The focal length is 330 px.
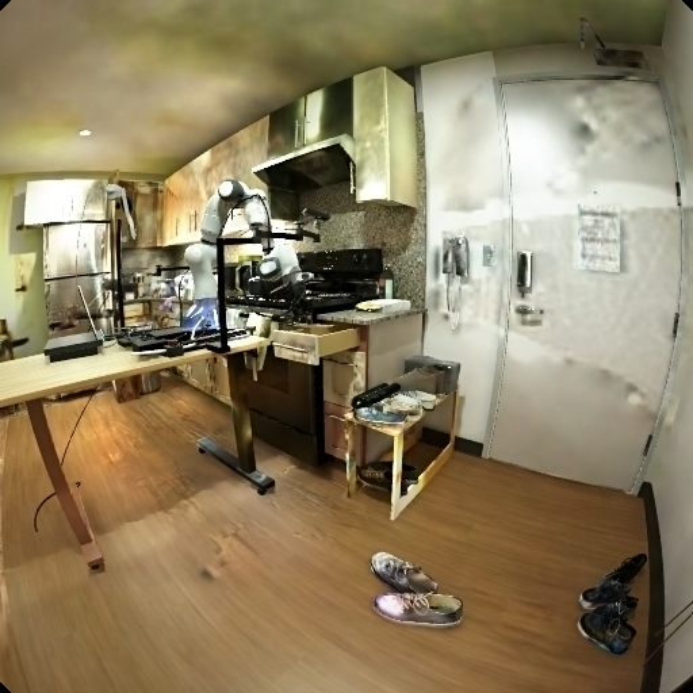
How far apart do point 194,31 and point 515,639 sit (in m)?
2.970

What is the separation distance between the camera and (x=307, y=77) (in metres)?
1.739

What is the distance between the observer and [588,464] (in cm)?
139.4

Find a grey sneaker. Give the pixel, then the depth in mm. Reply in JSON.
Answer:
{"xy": [404, 573], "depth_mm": 947}

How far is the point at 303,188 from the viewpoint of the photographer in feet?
7.442

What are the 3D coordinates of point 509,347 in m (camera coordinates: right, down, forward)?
(0.866, 0.004, 1.621)

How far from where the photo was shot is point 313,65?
5.205 ft

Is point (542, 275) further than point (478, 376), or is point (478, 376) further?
point (478, 376)

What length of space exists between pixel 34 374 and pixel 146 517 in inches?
33.03

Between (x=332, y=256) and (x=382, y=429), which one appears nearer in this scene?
(x=382, y=429)

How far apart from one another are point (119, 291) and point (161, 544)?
1.214 metres

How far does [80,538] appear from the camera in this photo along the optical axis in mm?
862

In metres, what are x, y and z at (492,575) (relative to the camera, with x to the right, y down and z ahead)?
(0.551, 0.869, 0.965)

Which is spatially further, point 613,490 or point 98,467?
point 98,467

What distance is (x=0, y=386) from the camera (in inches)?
25.69

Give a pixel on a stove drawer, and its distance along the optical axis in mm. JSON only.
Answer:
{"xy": [264, 432], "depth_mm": 1937}

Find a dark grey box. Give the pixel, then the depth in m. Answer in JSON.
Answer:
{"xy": [450, 372], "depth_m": 1.601}

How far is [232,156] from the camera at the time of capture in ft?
7.550

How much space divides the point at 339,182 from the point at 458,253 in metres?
0.970

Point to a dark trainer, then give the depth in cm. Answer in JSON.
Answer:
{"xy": [602, 597], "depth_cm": 68.2}

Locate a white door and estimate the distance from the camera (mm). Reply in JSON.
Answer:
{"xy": [621, 310], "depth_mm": 1203}

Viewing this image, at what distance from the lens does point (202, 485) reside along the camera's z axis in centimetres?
153.7

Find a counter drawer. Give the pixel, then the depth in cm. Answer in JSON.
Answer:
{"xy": [295, 347], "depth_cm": 129.0}
